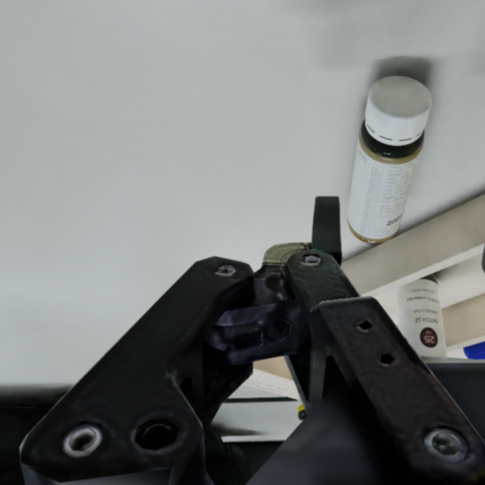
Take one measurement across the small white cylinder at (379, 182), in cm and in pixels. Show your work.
Real size ≈ 2.3 cm
Edges: (352, 177), (410, 189)
Apparent size = √((410 - 352)² + (189 - 177)²) = 59 px
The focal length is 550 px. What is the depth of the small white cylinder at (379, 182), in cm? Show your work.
Distance from the camera = focal length × real size / apparent size = 550 × 2.3 / 59 = 21.4 cm
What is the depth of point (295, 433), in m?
0.082
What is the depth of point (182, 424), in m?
0.077
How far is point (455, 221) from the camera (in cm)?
25.2
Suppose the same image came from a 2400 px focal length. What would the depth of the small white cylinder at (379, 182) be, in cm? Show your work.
Distance from the camera = focal length × real size / apparent size = 2400 × 2.3 / 59 = 93.6 cm
